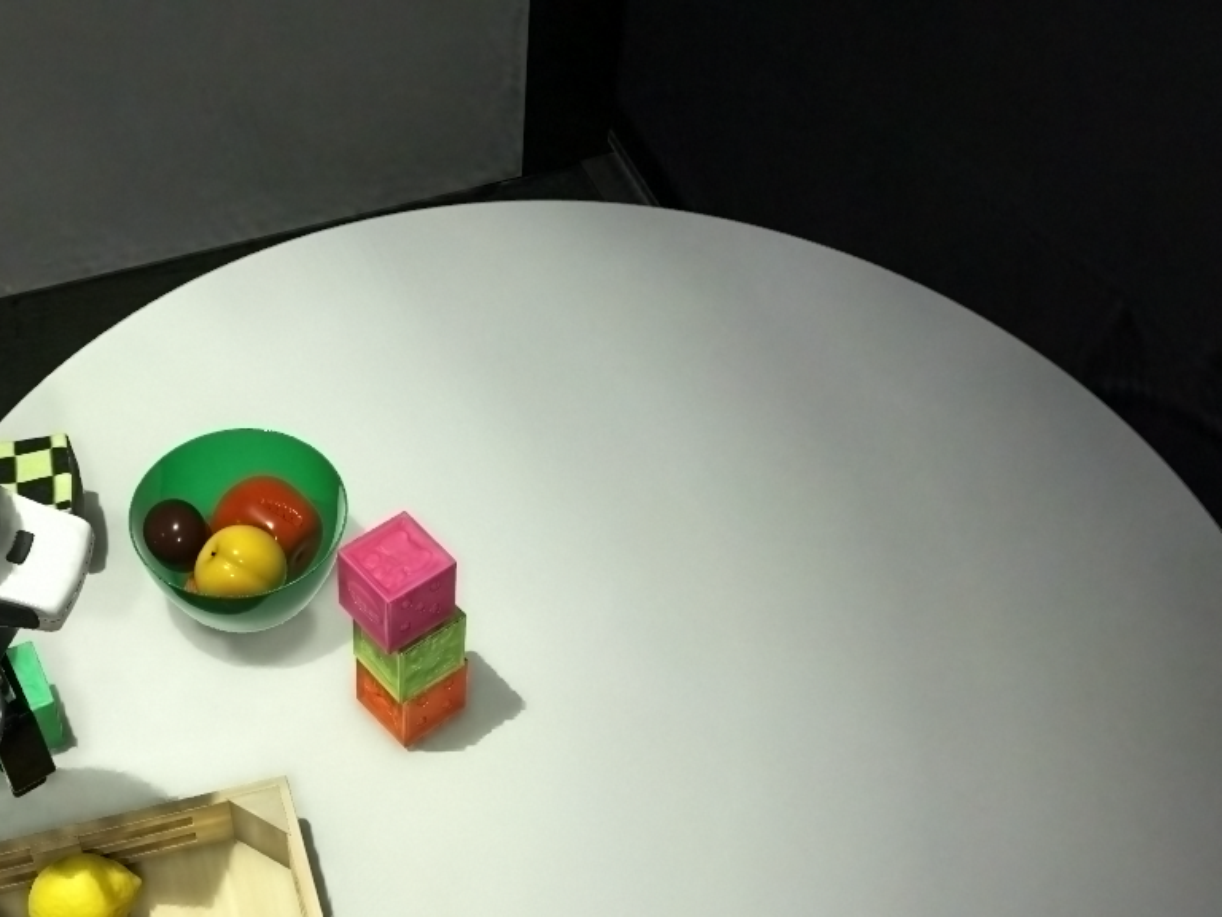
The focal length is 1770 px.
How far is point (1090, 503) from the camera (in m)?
1.337
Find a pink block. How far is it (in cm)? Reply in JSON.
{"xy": [398, 605], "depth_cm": 109.1}
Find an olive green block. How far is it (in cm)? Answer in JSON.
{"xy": [412, 667], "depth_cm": 113.8}
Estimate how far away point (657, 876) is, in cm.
113.6
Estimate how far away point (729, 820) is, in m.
1.162
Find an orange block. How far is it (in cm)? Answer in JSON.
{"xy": [382, 706], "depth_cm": 119.4}
